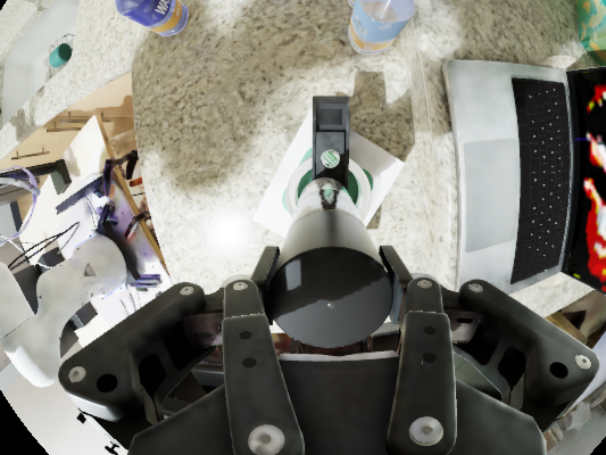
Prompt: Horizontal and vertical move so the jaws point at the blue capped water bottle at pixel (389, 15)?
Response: right 6.6 cm, up 19.6 cm

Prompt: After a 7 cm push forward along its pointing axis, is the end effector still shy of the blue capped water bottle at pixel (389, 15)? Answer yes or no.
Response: yes

